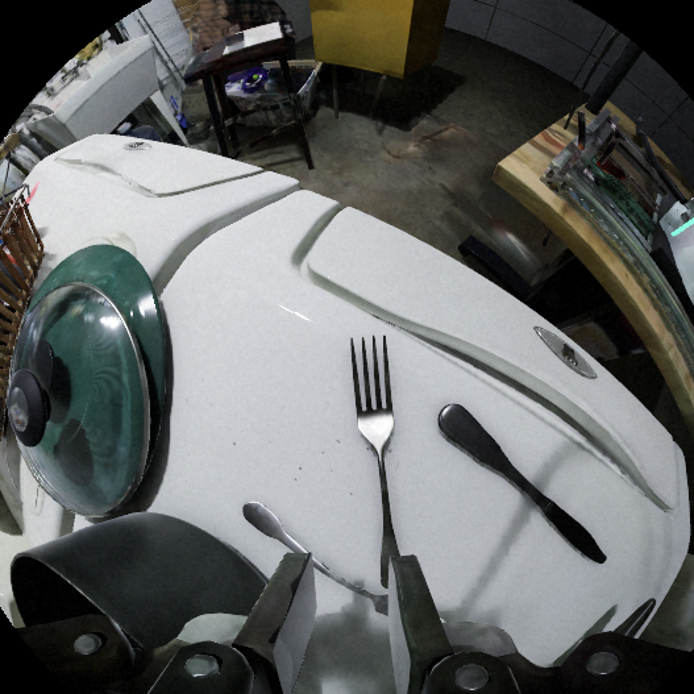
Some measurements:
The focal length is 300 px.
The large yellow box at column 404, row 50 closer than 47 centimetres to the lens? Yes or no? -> no
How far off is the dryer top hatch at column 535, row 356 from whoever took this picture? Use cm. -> 22.5 centimetres
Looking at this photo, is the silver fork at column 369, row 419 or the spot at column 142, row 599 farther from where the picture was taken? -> the silver fork at column 369, row 419
